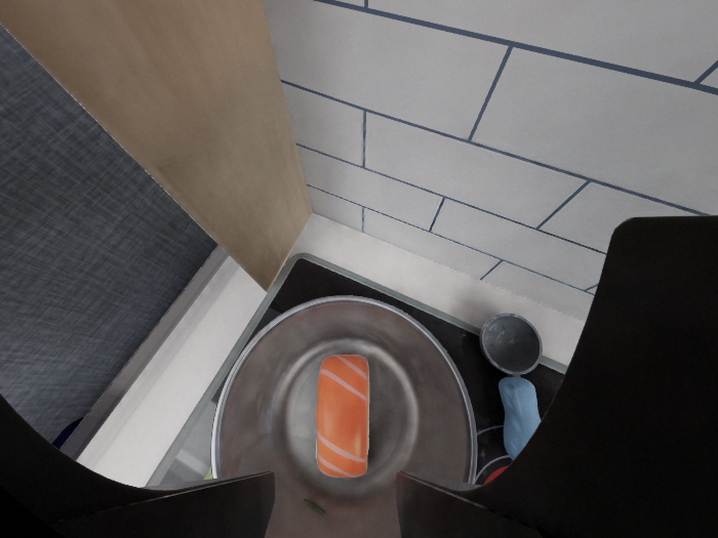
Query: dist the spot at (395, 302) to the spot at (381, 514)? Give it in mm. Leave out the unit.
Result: 117
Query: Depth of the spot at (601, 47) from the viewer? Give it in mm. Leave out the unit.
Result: 77
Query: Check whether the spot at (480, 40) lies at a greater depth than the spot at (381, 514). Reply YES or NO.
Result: NO
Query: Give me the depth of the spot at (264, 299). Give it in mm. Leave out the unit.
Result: 203
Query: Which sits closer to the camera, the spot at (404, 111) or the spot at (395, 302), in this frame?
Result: spot at (404, 111)
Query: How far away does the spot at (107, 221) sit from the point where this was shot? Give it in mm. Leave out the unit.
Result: 204
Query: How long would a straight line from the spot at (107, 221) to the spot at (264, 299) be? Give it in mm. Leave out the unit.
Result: 131
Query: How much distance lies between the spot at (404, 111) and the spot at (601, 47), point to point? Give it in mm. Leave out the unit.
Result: 64
